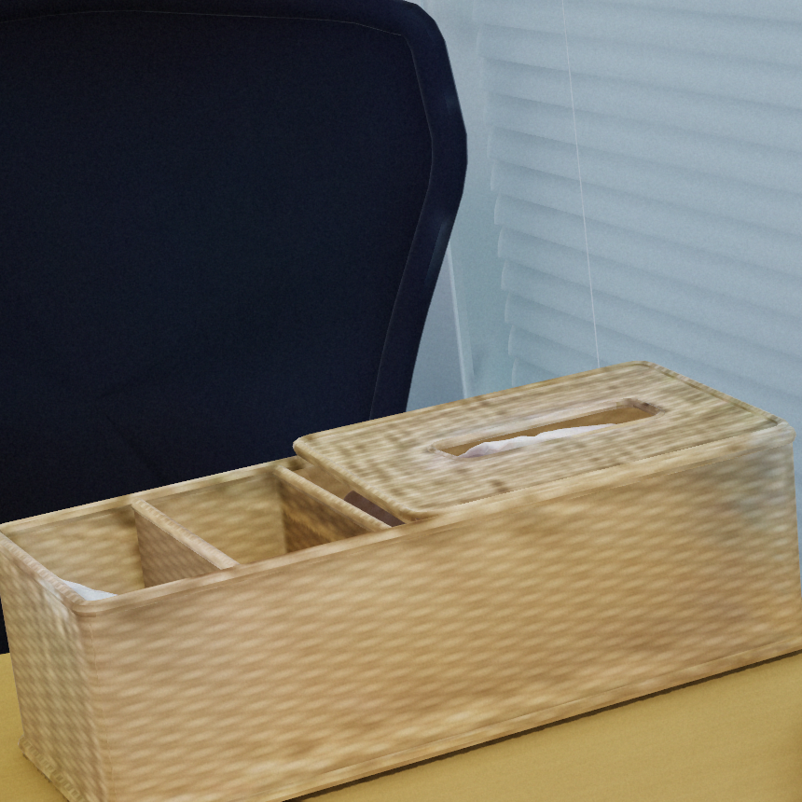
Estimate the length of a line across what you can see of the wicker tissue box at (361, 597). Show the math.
Physical size ≈ 31.7 cm
Edges: (17, 698), (794, 472)
Apparent size = sqrt((794 - 17)^2 + (698 - 472)^2) = 809 px
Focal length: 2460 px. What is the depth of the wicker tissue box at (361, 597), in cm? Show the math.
Depth = focal length * physical size / apparent size = 2460 * 31.7 / 809 = 96.4 cm
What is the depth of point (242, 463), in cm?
164.4
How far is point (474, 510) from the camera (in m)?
0.921
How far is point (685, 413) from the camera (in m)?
1.013
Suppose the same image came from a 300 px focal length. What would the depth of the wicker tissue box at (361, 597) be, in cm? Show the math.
Depth = focal length * physical size / apparent size = 300 * 31.7 / 809 = 11.8 cm
